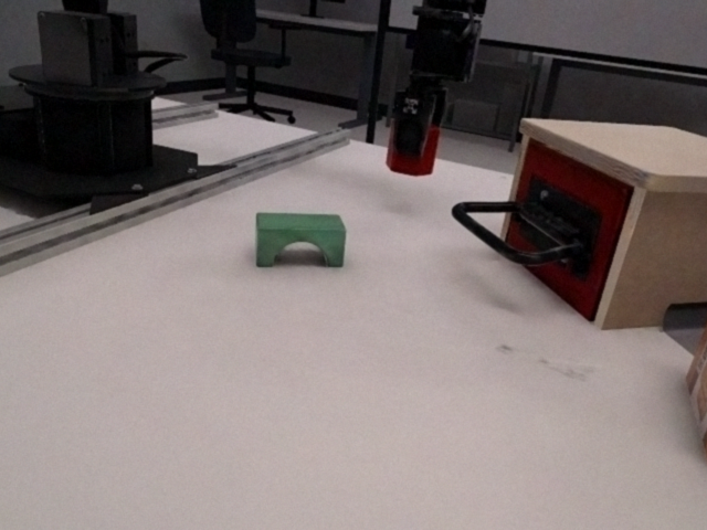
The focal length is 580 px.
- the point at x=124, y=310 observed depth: 0.332m
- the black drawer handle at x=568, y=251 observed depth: 0.361m
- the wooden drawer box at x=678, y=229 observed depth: 0.343m
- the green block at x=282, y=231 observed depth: 0.391m
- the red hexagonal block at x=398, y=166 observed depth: 0.497m
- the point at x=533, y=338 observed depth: 0.347m
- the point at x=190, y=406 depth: 0.263m
